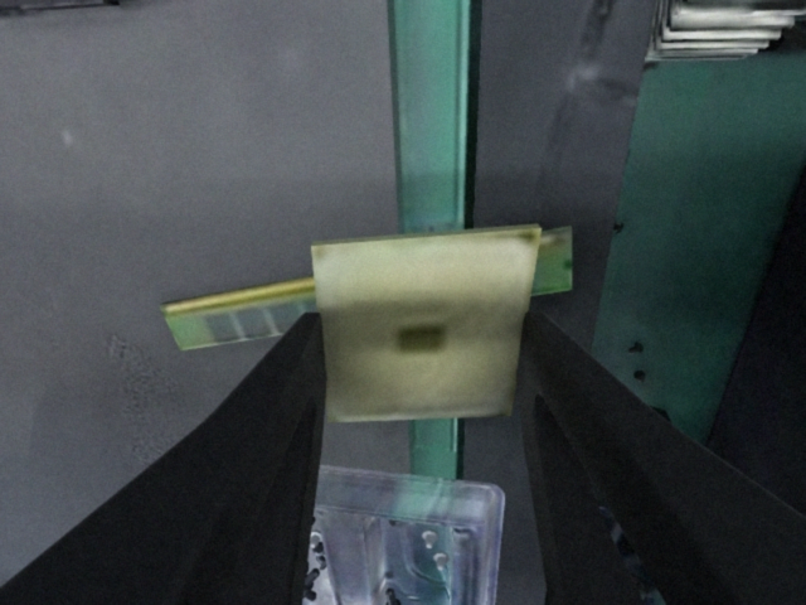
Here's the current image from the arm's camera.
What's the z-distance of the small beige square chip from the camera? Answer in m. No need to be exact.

0.09 meters.

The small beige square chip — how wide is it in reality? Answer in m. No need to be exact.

0.04 meters.

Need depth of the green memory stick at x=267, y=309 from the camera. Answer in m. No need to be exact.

0.14 meters.

